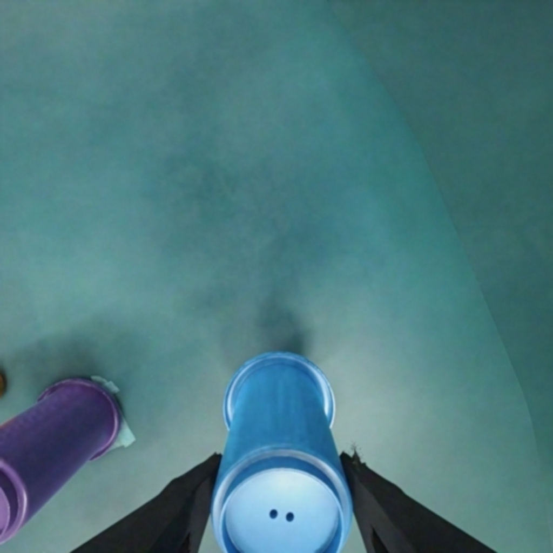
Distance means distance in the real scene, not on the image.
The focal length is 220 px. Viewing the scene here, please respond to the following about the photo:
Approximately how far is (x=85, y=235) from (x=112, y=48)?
152mm

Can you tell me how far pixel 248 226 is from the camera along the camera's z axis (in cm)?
18.4

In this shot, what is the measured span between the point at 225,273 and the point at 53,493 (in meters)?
0.184

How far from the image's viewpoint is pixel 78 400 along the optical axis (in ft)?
0.572

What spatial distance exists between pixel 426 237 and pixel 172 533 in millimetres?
227

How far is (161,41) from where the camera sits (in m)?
0.175

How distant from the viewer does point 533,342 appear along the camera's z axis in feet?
0.559

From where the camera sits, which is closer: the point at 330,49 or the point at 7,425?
the point at 7,425

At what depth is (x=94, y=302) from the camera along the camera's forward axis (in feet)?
0.615

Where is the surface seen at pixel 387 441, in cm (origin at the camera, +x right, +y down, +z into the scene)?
(10.0, 14.9, 19.6)

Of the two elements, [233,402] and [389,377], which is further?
[389,377]

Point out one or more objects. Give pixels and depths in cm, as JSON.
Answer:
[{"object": "blue cup", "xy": [305, 511], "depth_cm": 8.2}, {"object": "purple cup", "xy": [45, 443], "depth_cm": 14.2}]

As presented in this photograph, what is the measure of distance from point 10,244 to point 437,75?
14.03 inches

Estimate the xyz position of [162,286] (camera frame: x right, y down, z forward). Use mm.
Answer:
(-98, 9, 187)

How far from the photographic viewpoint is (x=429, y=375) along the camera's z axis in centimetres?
19.2

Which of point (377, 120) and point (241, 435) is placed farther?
point (377, 120)

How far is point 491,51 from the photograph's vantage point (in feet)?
0.410

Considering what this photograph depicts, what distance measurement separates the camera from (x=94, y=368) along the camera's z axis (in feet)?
0.626
